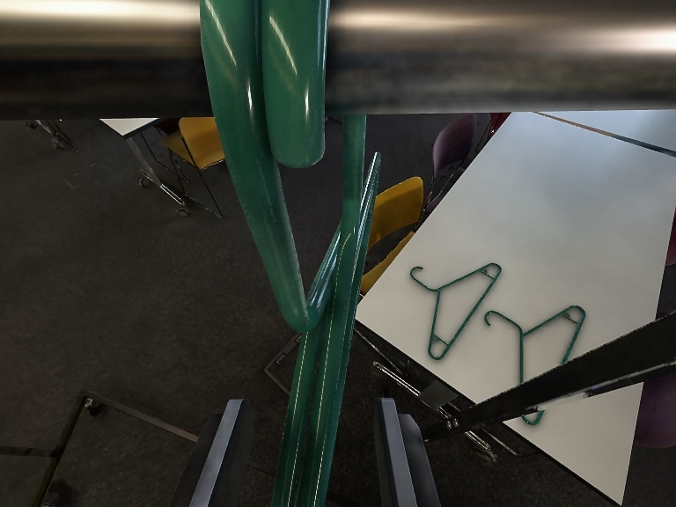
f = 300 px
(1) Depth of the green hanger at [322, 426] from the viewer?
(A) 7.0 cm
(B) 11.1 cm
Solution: (B) 11.1 cm
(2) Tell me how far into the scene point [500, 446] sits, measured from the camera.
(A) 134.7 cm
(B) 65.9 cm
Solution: (A) 134.7 cm
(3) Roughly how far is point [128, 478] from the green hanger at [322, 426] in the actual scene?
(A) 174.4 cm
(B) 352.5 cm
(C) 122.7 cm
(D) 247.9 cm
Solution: (A) 174.4 cm
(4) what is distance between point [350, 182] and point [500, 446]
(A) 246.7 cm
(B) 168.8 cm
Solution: (B) 168.8 cm
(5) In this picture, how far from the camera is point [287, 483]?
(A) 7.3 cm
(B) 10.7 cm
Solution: (B) 10.7 cm
